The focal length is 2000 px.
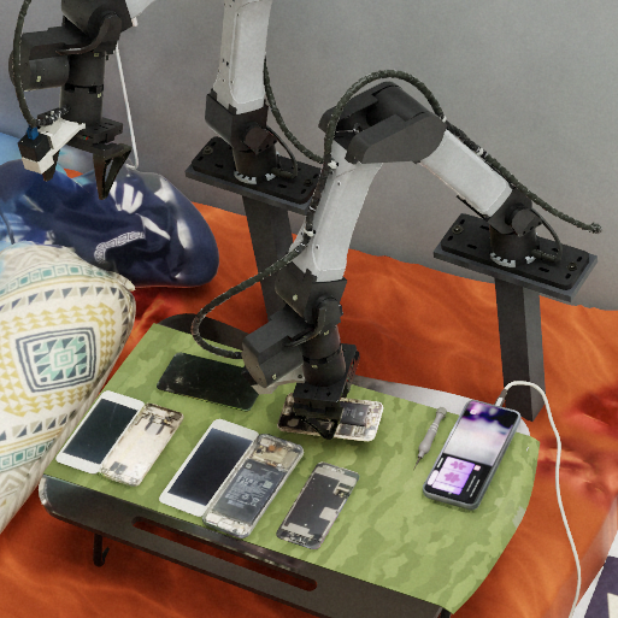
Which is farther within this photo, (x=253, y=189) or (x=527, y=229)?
(x=253, y=189)

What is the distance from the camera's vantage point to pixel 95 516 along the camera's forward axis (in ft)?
8.905

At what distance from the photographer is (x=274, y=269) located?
2473mm

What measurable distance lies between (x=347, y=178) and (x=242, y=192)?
51.6cm

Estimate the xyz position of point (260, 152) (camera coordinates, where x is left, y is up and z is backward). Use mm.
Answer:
(69, 226, -2878)

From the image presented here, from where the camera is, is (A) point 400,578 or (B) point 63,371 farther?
(B) point 63,371

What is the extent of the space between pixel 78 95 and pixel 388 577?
74.4 centimetres

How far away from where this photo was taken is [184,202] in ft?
10.728

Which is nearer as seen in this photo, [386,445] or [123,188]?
[386,445]

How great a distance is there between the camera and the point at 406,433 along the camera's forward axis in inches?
107.99

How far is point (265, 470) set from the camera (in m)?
2.716

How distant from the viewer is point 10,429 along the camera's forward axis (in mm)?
2924

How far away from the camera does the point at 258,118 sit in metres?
2.833

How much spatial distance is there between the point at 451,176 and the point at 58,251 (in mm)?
861

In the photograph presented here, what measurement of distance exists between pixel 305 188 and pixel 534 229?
0.365 meters

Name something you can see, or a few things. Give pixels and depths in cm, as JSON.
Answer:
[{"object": "charging phone", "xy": [468, 440], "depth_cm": 270.4}, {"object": "green printed desk mat", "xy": [392, 539], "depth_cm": 262.3}, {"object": "open dark phone", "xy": [242, 511], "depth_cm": 267.3}]

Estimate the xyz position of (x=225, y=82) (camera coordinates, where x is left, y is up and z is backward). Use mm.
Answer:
(116, 317, -2795)

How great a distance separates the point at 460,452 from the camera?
2.692m
